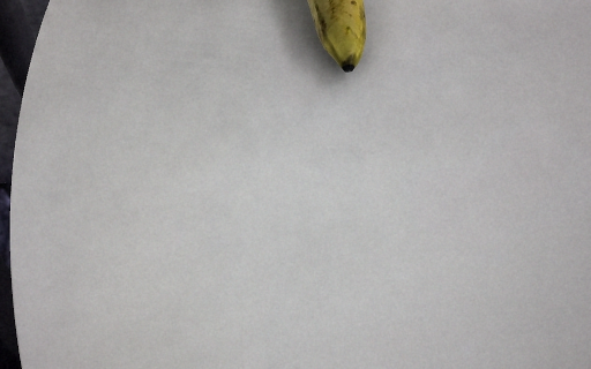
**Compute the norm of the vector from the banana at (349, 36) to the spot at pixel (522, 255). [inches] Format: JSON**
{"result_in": 7.2}

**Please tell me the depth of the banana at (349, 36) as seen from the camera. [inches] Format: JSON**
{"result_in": 24.0}

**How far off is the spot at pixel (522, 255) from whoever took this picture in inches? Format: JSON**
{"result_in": 22.3}

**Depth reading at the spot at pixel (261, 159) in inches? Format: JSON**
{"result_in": 23.7}

